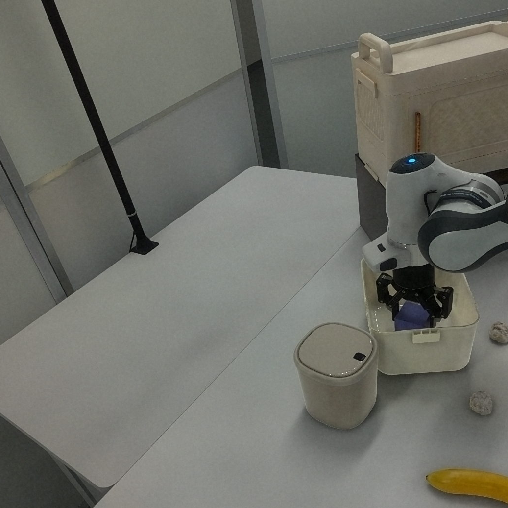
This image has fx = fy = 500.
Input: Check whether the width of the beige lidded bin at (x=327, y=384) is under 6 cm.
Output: No
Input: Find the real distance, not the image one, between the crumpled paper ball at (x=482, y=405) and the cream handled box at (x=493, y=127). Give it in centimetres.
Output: They're about 56.7 cm apart.
